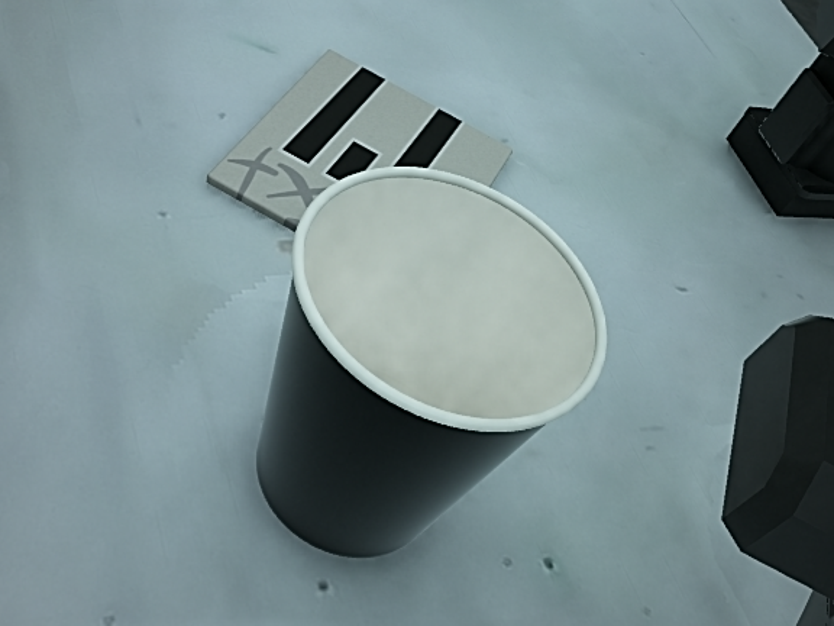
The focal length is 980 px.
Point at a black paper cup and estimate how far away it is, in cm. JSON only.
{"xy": [372, 435], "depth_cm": 24.5}
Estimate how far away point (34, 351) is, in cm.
31.7
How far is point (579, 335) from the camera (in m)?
0.274
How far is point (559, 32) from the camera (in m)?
0.558
